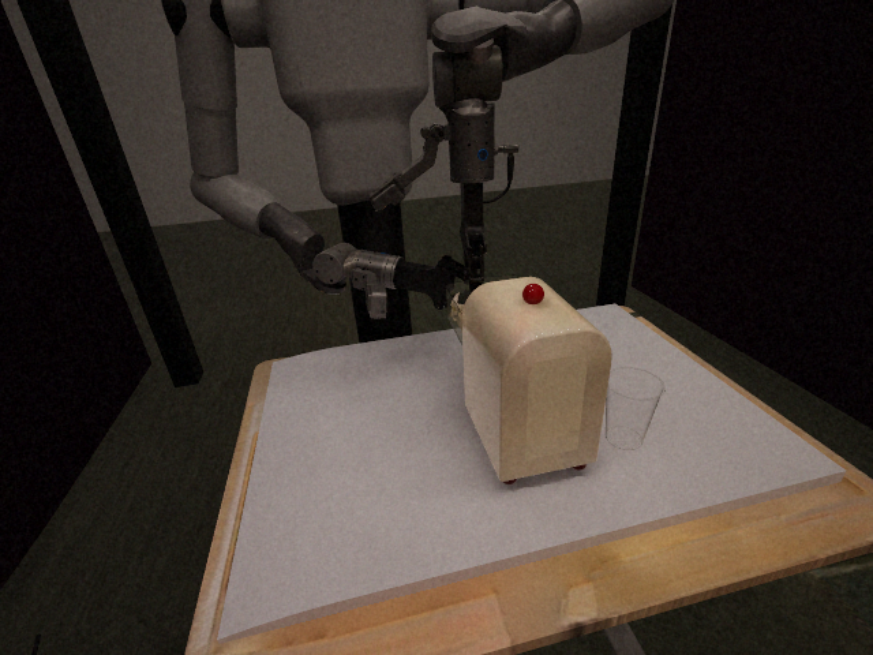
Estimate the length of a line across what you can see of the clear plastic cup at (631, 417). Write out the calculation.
Actual span ~ 10.8 cm
Endpoints: (627, 449), (639, 368)
Span in the image = sqrt((639 - 627)**2 + (449 - 368)**2) = 82 px
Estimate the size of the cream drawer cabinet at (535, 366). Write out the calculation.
Actual span ~ 24.3 cm
Endpoints: (517, 275), (556, 470)
Span in the image = sqrt((556 - 517)**2 + (470 - 275)**2) = 199 px
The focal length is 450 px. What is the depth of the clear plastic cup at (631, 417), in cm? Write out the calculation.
Distance from the camera = focal length * actual span / span in the image = 450 * 10.8 / 82 = 59.3 cm
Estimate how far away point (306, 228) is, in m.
0.80
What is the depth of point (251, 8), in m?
0.69
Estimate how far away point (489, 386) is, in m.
0.51
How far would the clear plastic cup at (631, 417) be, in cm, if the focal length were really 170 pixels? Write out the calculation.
Distance from the camera = focal length * actual span / span in the image = 170 * 10.8 / 82 = 22.4 cm
